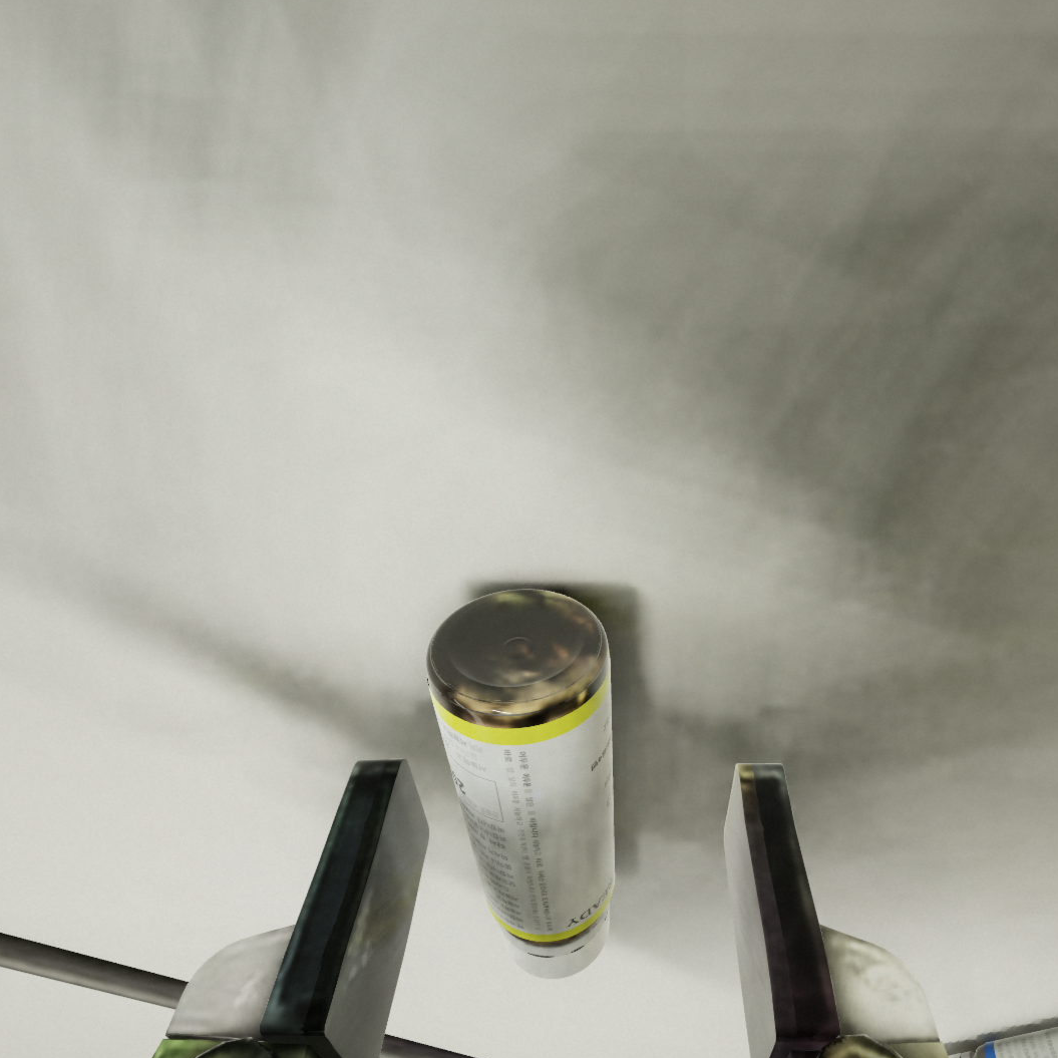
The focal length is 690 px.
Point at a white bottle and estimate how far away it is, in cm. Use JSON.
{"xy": [556, 742], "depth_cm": 8.5}
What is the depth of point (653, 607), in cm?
10.1
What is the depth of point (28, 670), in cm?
10.9
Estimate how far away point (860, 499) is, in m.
0.09
